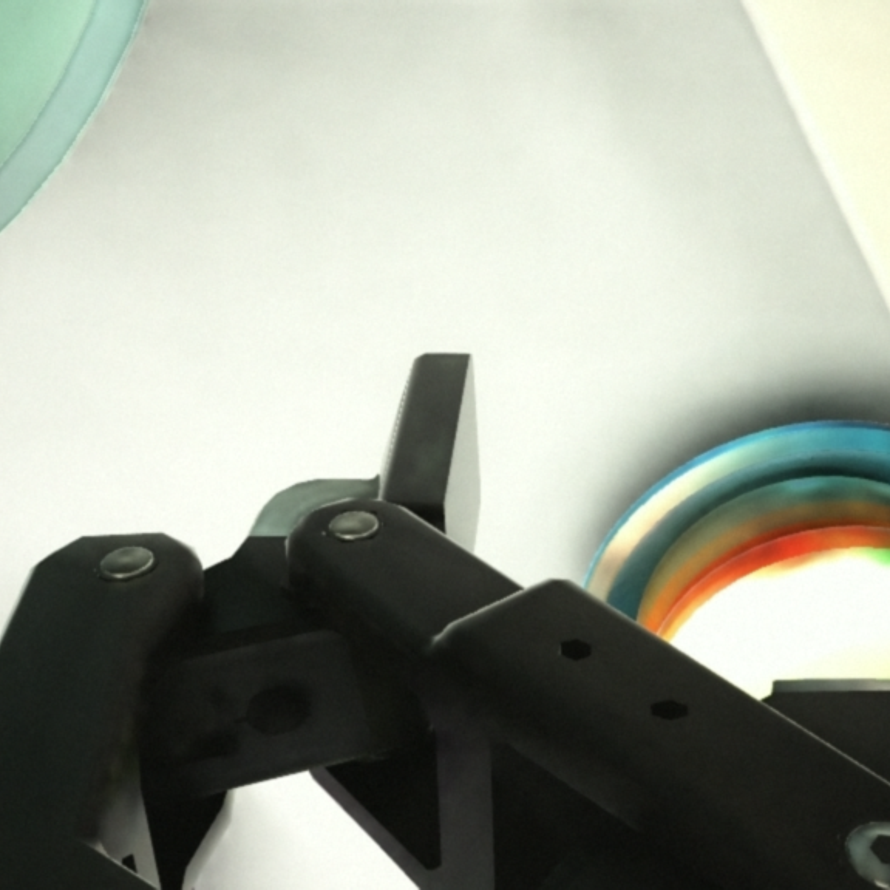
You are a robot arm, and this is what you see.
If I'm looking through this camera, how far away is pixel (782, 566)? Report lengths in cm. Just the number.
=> 22
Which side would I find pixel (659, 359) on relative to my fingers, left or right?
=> left
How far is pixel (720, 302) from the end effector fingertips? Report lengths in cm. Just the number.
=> 7
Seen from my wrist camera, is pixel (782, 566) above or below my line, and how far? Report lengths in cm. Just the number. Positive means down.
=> 5
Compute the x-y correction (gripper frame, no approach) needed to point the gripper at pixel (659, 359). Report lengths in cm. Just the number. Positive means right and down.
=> (-2, 3)
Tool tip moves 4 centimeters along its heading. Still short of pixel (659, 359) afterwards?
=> yes
